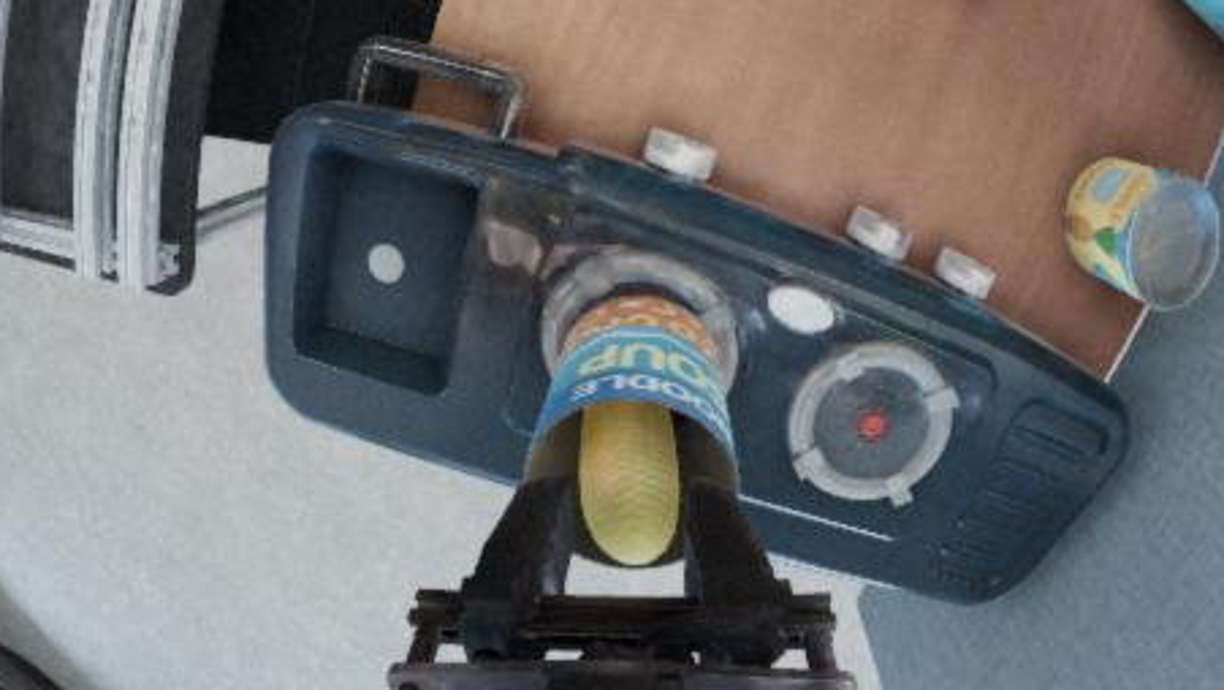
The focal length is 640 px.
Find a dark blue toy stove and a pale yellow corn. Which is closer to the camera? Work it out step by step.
Dark blue toy stove: pixel (514, 245), depth ~ 23.3 cm
Pale yellow corn: pixel (649, 471), depth ~ 19.2 cm
Depths: 19.2 < 23.3
Closer to the camera: pale yellow corn
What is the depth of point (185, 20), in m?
0.233
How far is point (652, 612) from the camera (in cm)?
14.2
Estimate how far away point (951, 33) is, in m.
0.223
